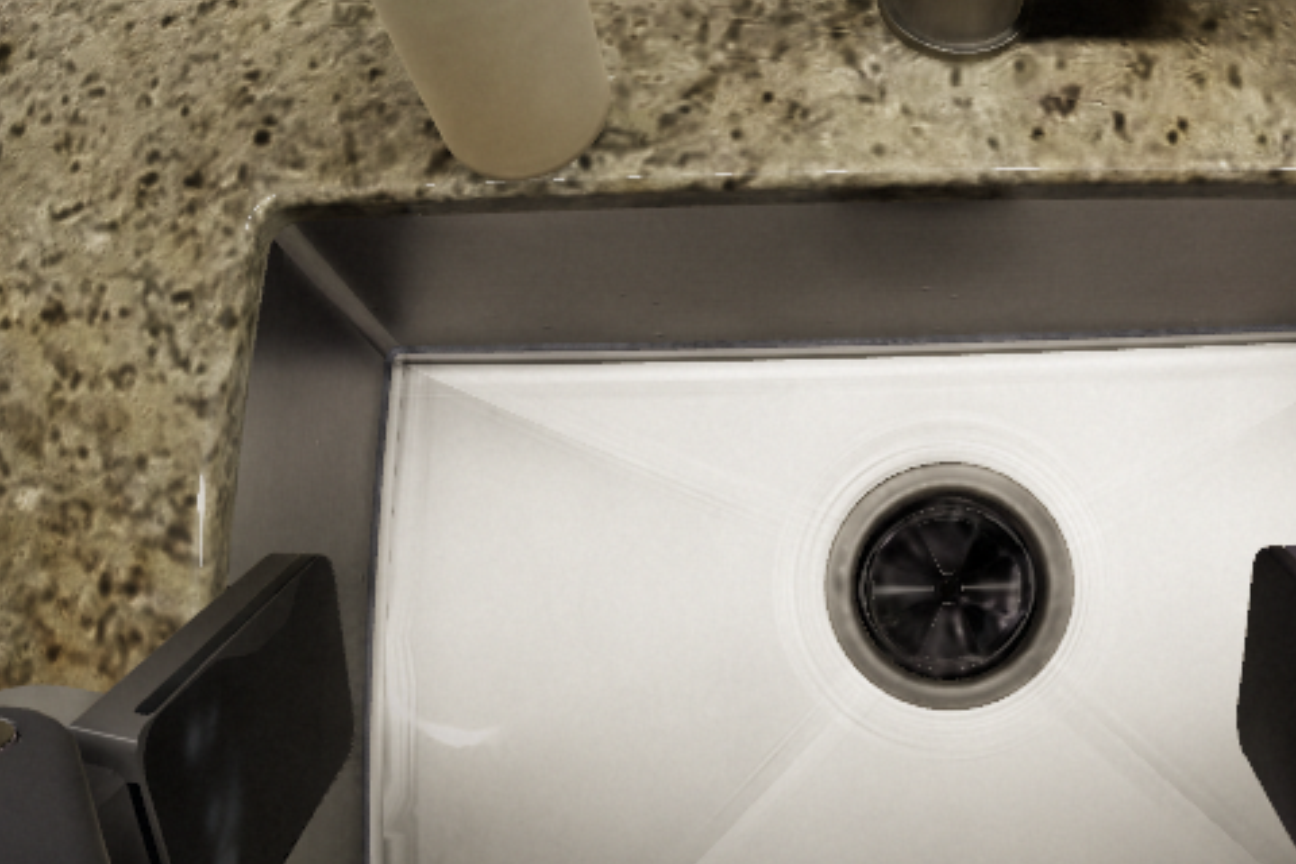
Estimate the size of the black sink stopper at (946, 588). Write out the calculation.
Real size: about 8.5 cm
Endpoints: (946, 496), (946, 679)
Size in the image = 679 - 496 = 183 px
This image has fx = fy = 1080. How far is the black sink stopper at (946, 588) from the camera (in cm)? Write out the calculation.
Distance from the camera = focal length * real size / size in the image = 1080 * 8.5 / 183 = 50.2 cm
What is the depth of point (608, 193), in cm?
35.9
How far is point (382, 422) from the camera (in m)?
0.475
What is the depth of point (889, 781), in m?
0.428
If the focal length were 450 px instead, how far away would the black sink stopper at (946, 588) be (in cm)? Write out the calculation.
Distance from the camera = focal length * real size / size in the image = 450 * 8.5 / 183 = 20.9 cm
